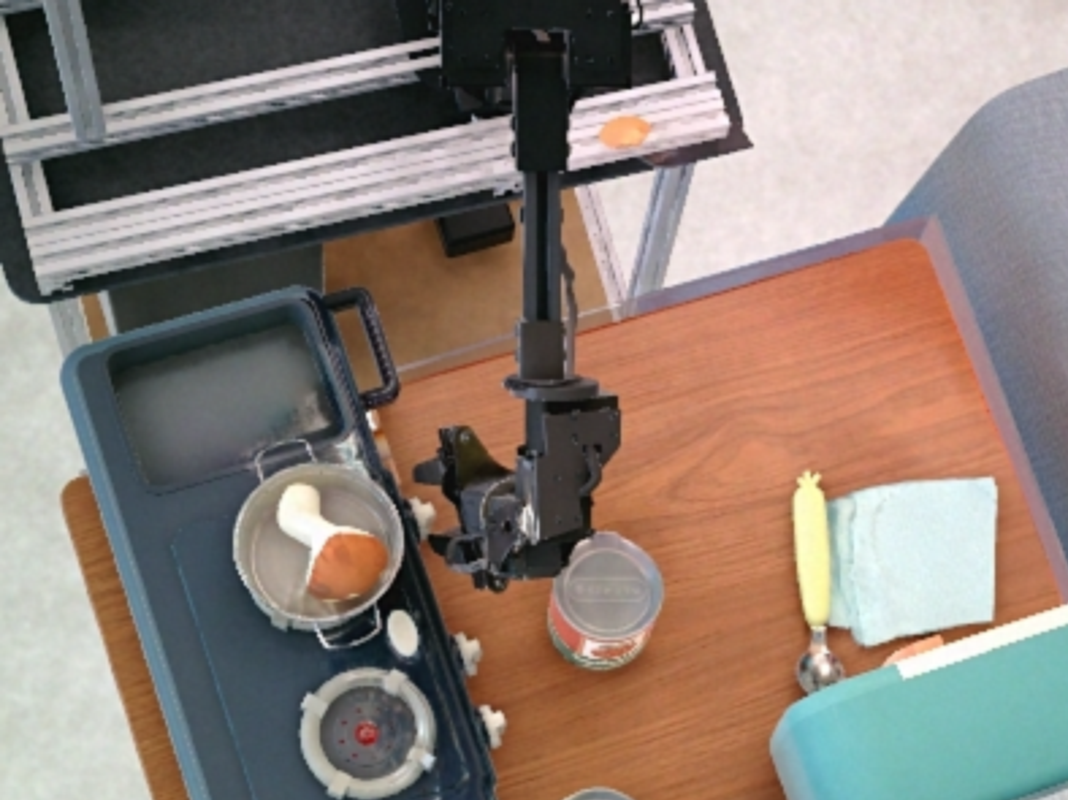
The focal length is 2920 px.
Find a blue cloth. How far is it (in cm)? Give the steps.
Position in the image: (909, 565)
Opposite edges: (829, 564), (994, 560)
Apparent size = √((994 − 829)² + (564 − 560)²) = 165 px
Real size ≈ 10.8 cm
Depth = focal length × real size ÷ apparent size = 2920 × 10.8 ÷ 165 = 191.1 cm
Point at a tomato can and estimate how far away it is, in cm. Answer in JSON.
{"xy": [600, 570], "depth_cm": 177.7}
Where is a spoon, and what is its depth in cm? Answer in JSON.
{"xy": [811, 671], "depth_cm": 185.1}
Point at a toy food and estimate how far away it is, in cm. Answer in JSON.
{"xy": [342, 549], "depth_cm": 172.0}
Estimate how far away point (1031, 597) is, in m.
1.898
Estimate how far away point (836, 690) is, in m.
1.702
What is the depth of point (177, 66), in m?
1.941
